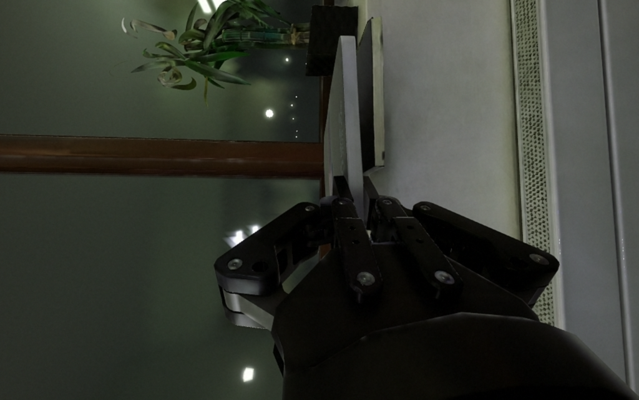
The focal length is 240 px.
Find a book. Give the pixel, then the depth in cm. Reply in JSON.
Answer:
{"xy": [347, 164], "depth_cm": 15.6}

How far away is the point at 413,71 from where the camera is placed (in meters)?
0.29

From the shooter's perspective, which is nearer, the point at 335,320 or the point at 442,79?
the point at 335,320

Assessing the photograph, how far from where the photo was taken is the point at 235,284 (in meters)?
0.08

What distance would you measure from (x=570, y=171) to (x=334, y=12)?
340 millimetres

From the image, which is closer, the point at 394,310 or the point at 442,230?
the point at 394,310

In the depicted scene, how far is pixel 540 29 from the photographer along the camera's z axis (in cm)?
26.3

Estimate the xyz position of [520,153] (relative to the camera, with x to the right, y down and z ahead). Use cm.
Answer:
(23.9, -5.5, 28.6)

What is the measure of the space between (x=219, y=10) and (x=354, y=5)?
0.626 ft

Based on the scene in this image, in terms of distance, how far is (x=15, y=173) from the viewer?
437mm

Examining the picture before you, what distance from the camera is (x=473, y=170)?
0.29 meters

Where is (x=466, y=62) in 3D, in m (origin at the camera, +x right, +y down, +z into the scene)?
(0.182, -0.170, 0.298)

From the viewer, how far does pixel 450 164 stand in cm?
28.9

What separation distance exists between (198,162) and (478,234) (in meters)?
0.40

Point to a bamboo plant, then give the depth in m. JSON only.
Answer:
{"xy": [339, 23], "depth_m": 0.333}

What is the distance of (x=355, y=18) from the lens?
1.087 feet

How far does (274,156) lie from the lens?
0.38 m

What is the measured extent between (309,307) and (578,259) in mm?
317

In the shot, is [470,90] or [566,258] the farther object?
[470,90]
